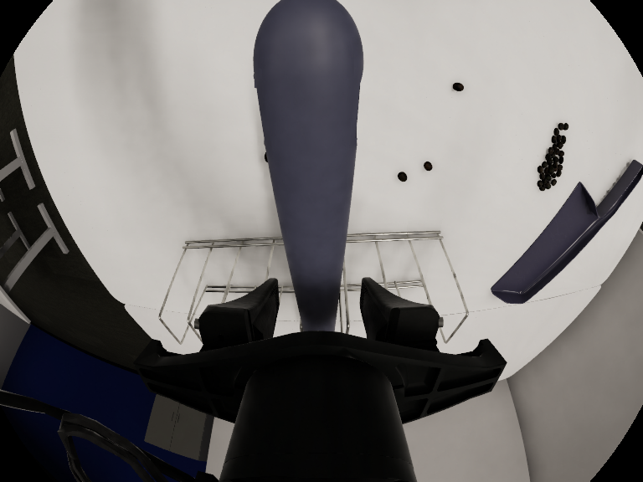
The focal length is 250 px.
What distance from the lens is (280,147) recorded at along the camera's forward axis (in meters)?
0.06

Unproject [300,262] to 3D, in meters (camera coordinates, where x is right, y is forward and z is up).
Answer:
(-0.009, 0.104, -0.009)

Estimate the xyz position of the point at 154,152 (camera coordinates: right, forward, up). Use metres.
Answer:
(-0.169, 0.201, 0.089)

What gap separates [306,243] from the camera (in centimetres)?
9.3

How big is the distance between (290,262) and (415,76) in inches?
6.92

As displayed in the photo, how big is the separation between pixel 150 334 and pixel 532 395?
1262 mm

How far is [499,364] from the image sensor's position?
0.08m

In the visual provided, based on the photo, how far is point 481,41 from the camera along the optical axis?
0.13 metres

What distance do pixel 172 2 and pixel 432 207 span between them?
0.32m

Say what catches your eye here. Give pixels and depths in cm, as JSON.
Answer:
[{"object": "grey purple brush", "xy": [319, 117], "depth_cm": 5.6}, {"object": "grey purple dustpan", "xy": [553, 238], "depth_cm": 25.9}, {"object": "silver wire rack", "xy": [197, 289], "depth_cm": 22.4}]

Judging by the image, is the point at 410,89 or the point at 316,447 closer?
the point at 316,447

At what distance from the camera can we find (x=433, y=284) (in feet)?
1.04

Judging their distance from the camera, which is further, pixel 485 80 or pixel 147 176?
pixel 147 176

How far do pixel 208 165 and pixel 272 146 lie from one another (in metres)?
0.18

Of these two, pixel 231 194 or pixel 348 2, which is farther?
pixel 231 194

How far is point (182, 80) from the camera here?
0.523ft

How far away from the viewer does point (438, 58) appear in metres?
0.15

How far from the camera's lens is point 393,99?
17.5 centimetres
